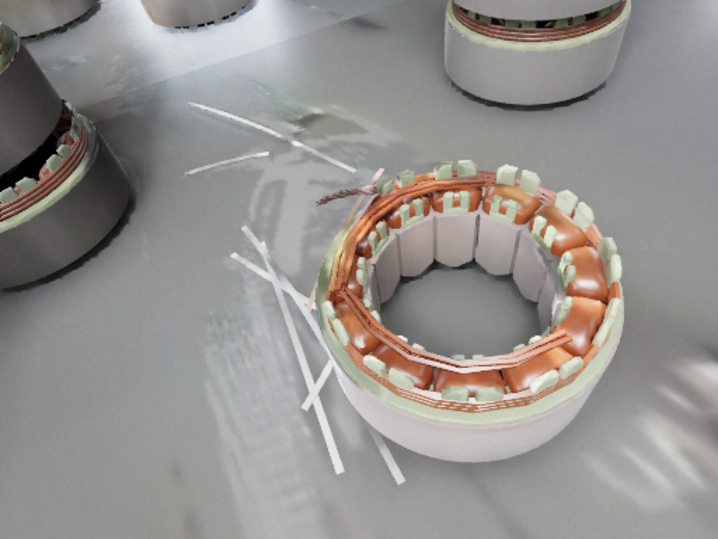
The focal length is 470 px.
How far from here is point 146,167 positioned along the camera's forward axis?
1.127 ft

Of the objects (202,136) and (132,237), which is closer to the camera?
(132,237)

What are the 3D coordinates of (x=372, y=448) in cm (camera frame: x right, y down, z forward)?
(0.6, 7.6, 20.0)

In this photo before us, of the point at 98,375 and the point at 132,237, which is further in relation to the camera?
the point at 132,237

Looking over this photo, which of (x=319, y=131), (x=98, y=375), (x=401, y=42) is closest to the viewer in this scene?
(x=98, y=375)

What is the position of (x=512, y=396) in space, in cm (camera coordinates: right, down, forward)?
(4.9, 4.0, 15.0)

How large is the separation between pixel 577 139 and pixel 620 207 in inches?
2.45

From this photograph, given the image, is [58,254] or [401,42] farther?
[401,42]

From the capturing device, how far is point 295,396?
8.62 inches

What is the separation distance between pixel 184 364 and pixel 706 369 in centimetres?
23.9

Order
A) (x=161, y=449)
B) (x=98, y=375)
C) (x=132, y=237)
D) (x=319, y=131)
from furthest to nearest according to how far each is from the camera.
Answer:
(x=319, y=131) > (x=132, y=237) > (x=98, y=375) > (x=161, y=449)

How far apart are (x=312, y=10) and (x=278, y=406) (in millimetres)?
407

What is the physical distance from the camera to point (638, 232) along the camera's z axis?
0.252 metres

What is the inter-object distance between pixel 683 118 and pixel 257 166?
0.280m

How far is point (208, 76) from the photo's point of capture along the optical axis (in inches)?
16.32

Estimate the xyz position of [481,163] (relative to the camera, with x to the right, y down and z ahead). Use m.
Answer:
(0.078, -0.067, 0.300)

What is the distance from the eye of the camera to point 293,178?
31.5 cm

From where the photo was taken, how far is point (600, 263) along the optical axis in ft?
0.585

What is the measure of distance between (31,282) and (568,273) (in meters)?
0.298

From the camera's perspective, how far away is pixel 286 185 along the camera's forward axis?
31.1 centimetres

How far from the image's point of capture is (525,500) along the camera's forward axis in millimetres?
181

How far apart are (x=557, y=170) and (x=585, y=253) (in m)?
0.123

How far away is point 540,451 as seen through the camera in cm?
19.1
